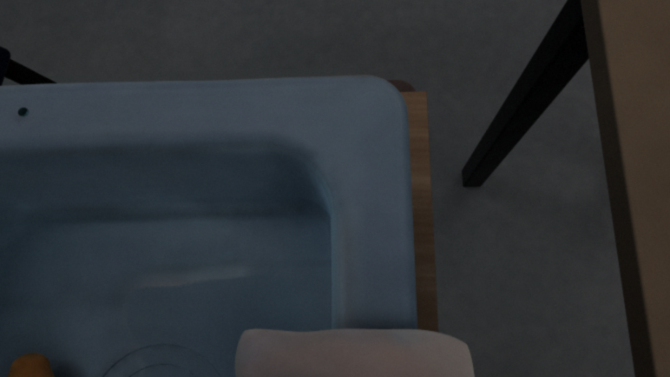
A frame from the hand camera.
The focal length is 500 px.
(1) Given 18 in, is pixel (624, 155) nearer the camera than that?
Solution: Yes.
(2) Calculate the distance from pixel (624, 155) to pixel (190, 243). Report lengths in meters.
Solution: Roughly 0.238 m.
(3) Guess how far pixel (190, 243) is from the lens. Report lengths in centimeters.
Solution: Roughly 22.4 cm.
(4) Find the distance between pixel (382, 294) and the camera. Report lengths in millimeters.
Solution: Roughly 159 mm.
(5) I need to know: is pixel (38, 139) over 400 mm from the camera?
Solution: No.
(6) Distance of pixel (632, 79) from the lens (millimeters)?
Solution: Roughly 289 mm.
